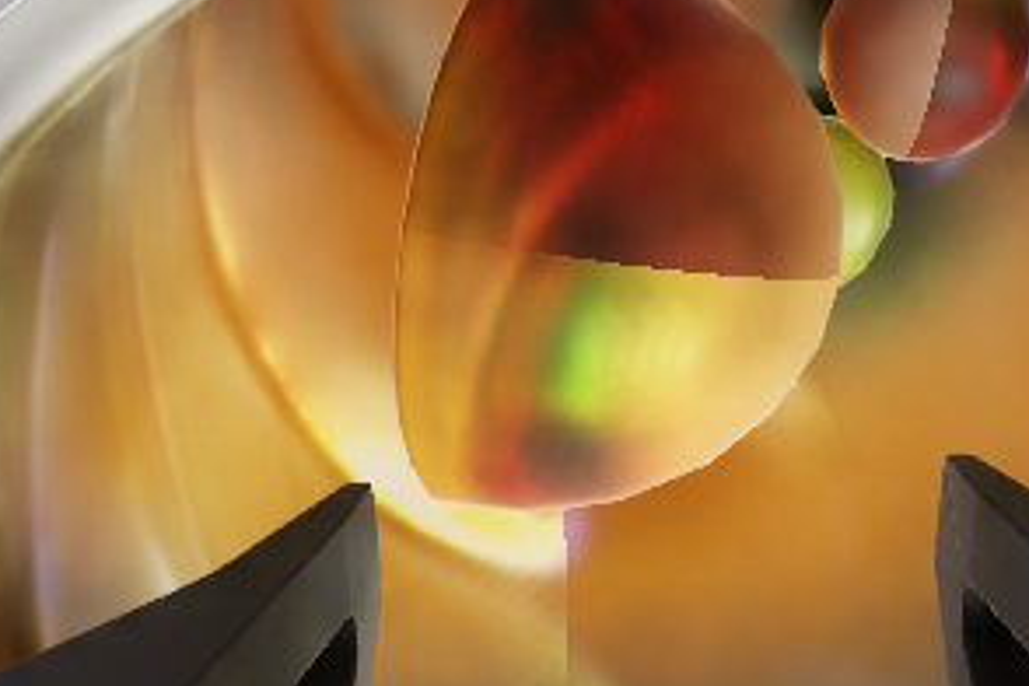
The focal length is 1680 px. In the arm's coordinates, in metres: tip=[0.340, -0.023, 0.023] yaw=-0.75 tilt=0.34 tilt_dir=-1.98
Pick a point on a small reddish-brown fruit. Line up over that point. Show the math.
Small reddish-brown fruit: pixel (897, 36)
Going straight down, the gripper lands at: (638, 390)
Error right in the picture ~ 0.037 m
Error up in the picture ~ 0.014 m
Picture right, in the arm's axes = (cos(yaw), sin(yaw)) = (cos(-0.75), sin(-0.75)) = (0.732, -0.682)
Picture up, in the arm's axes = (-sin(yaw), cos(yaw)) = (0.682, 0.732)
Move = error right * picture right + error up * picture up = 0.037 * (0.732, -0.682) + 0.014 * (0.682, 0.732) = (0.037, -0.015) m
Goal = tip + move = (0.340, -0.023) + (0.037, -0.015) = (0.377, -0.038) m
Length of the move = sqrt(0.037**2 + (-0.015)**2) = 0.040 m
Lined up to begin with (within 0.02 m)? 0.040 >= 0.02, so no
